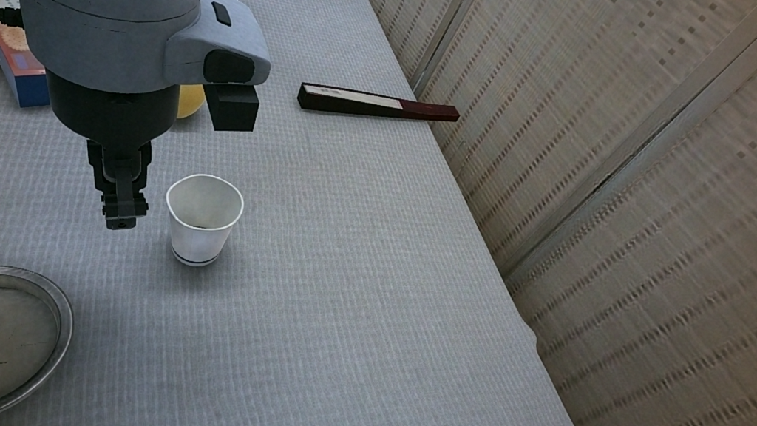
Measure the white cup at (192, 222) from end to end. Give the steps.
Physical span ≈ 9.9 cm
Edges: (174, 254), (219, 177)
Span in pixels = √((219 - 174)² + (254 - 177)²) = 89 px
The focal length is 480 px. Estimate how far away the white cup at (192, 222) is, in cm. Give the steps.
Depth = focal length × physical span / span in pixels = 480 × 9.9 / 89 = 53.4 cm
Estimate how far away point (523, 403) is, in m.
0.587
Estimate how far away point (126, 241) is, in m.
0.523
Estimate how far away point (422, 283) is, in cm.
64.6
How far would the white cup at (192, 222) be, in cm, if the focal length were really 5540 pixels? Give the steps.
Depth = focal length × physical span / span in pixels = 5540 × 9.9 / 89 = 616.2 cm
